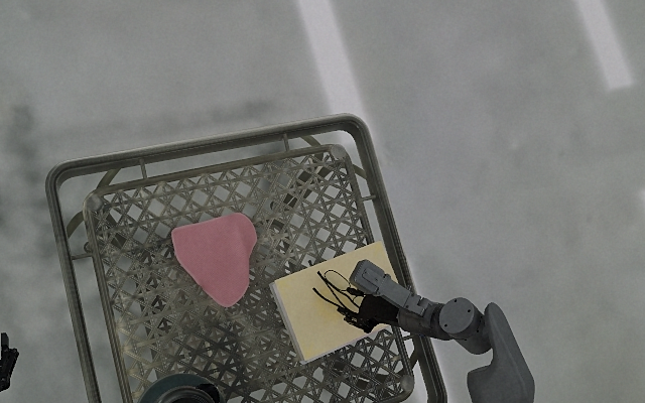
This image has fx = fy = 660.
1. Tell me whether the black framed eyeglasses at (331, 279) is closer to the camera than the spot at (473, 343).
no
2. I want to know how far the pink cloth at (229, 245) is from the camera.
118.7 centimeters
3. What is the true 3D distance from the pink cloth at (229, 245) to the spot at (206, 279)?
7.8 centimeters
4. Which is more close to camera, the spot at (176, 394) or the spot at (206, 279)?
the spot at (176, 394)
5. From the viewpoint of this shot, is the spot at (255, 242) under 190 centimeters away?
yes
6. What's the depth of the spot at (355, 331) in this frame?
121.4 centimeters
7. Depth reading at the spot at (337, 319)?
120.9 centimeters
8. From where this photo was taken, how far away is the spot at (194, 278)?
119.6 centimeters
